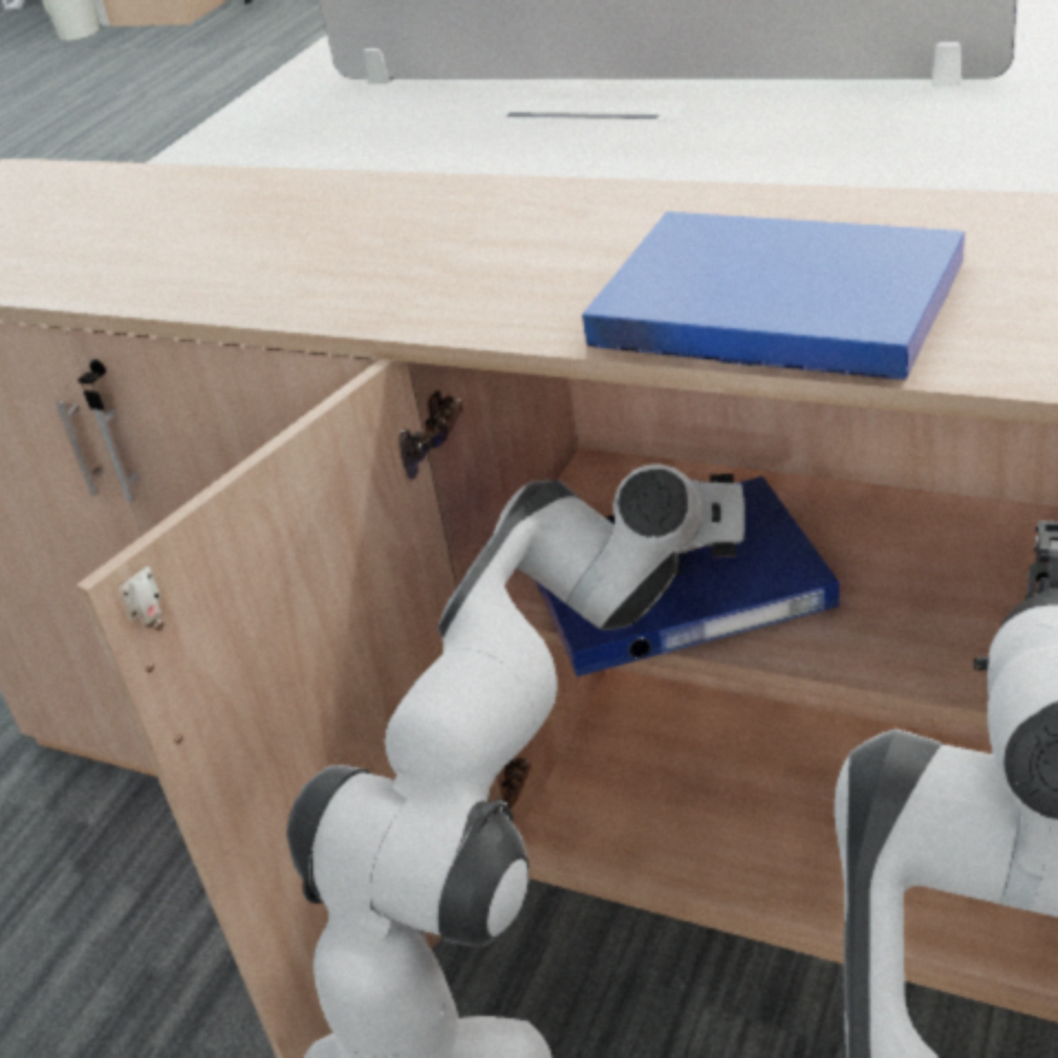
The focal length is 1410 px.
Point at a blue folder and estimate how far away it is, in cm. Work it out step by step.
Location: (880, 287)
Endpoints: (608, 283), (943, 306)
Span in the image = √((943 − 608)² + (306 − 283)²) = 336 px
Real span ≈ 32.1 cm
Depth = focal length × real span ÷ span in the image = 1410 × 32.1 ÷ 336 = 134.7 cm
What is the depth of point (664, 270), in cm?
142.7
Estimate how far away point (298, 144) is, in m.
2.388
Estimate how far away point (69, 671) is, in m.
2.178
